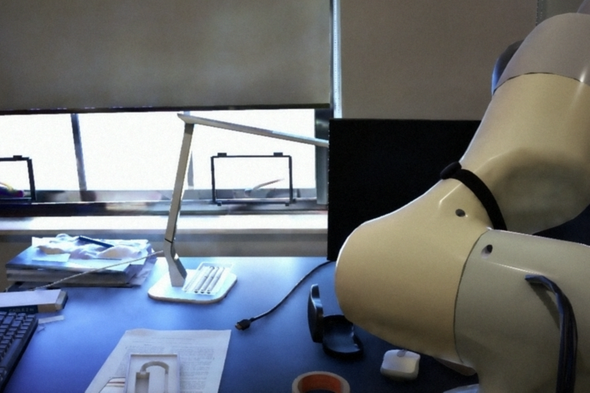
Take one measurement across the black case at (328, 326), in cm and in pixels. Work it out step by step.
Physical size ≈ 13.8 cm
Edges: (307, 304), (357, 357)
Size in the image = sqrt((357 - 307)^2 + (357 - 304)^2) = 73 px
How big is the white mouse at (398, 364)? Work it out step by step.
Physical size ≈ 6.2 cm
Edges: (382, 361), (418, 368)
Size in the image = sqrt((418 - 382)^2 + (368 - 361)^2) = 37 px
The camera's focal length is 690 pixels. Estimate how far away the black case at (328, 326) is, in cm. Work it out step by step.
Depth = focal length * physical size / size in the image = 690 * 13.8 / 73 = 130.4 cm
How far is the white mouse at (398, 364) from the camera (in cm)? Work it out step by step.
Depth = focal length * physical size / size in the image = 690 * 6.2 / 37 = 115.6 cm
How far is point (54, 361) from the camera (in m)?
1.292
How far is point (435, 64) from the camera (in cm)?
177.8
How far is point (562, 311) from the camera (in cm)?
41.2
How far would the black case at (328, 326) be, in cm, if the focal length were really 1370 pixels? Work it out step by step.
Depth = focal length * physical size / size in the image = 1370 * 13.8 / 73 = 259.0 cm
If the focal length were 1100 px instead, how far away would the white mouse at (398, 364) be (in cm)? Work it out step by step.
Depth = focal length * physical size / size in the image = 1100 * 6.2 / 37 = 184.3 cm
